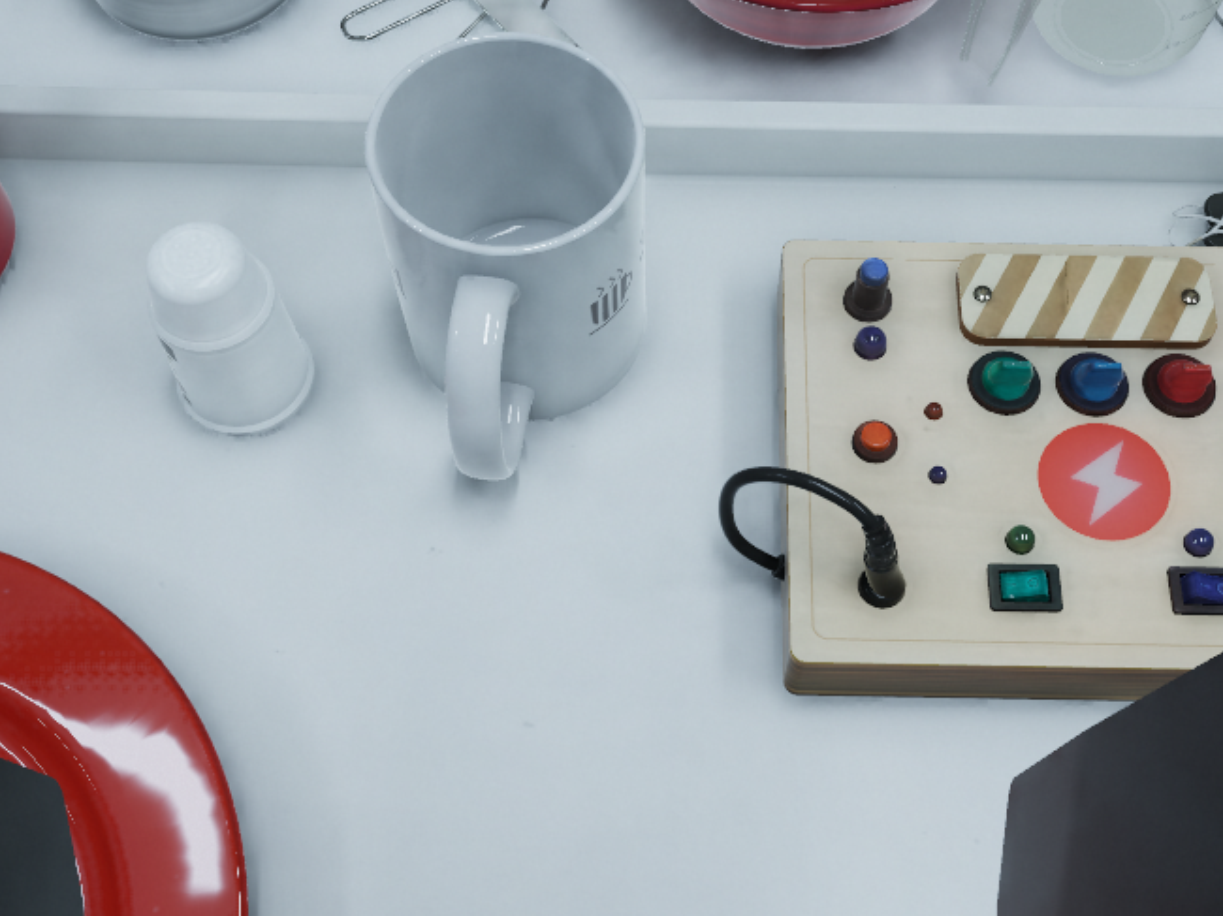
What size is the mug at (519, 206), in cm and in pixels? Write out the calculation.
Real span ≈ 12.3 cm
Edges: (476, 33), (571, 413)
Span in pixels = √((571 − 476)² + (413 − 33)²) = 392 px
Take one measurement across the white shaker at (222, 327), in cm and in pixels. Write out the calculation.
Real span ≈ 3.9 cm
Edges: (164, 350), (283, 305)
Span in pixels = √((283 − 164)² + (350 − 305)²) = 127 px
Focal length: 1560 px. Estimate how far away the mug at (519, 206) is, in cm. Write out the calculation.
Depth = focal length × real span / span in pixels = 1560 × 12.3 / 392 = 48.9 cm
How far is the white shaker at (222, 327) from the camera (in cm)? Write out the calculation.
Depth = focal length × real span / span in pixels = 1560 × 3.9 / 127 = 47.9 cm
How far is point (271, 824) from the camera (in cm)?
46.0
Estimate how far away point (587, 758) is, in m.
0.469
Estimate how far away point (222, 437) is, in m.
0.517
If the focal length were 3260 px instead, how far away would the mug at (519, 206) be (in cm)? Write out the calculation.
Depth = focal length × real span / span in pixels = 3260 × 12.3 / 392 = 102.3 cm
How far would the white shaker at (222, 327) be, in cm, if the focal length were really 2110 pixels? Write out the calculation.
Depth = focal length × real span / span in pixels = 2110 × 3.9 / 127 = 64.8 cm
